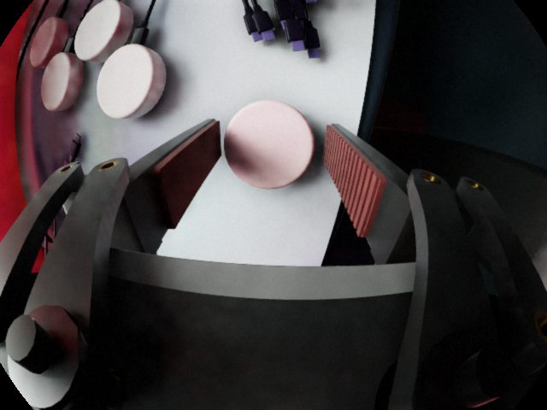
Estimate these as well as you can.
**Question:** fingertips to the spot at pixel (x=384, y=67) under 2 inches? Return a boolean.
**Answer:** False

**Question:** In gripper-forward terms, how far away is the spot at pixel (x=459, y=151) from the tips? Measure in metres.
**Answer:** ~0.154 metres

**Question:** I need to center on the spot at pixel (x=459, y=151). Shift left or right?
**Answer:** Right

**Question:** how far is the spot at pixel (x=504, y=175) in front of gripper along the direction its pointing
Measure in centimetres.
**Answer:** ~4.8 centimetres

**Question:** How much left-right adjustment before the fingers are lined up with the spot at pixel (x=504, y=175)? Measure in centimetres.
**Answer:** 30.8 centimetres to the right

